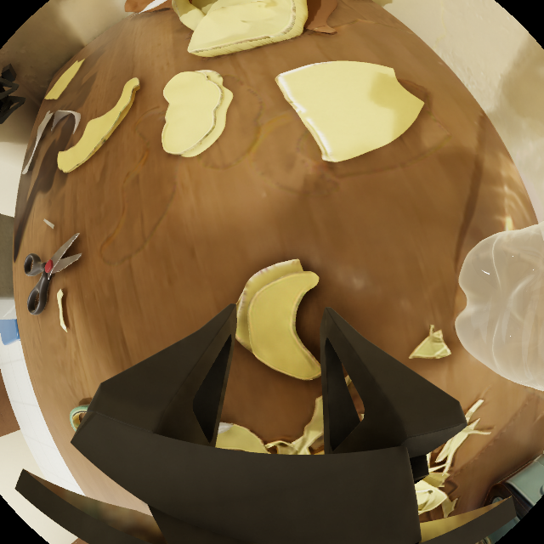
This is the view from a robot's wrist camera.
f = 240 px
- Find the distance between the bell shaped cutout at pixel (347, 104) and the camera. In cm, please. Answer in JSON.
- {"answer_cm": 14}
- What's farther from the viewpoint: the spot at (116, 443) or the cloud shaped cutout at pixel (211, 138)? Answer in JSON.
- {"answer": "cloud shaped cutout at pixel (211, 138)"}
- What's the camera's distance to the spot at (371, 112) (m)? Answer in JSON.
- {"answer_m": 0.14}
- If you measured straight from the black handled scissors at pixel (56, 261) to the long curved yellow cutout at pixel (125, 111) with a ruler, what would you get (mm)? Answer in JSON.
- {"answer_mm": 164}
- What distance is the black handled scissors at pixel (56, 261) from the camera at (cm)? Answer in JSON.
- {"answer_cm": 17}
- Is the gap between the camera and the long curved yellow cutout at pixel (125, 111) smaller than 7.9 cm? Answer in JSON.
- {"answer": false}
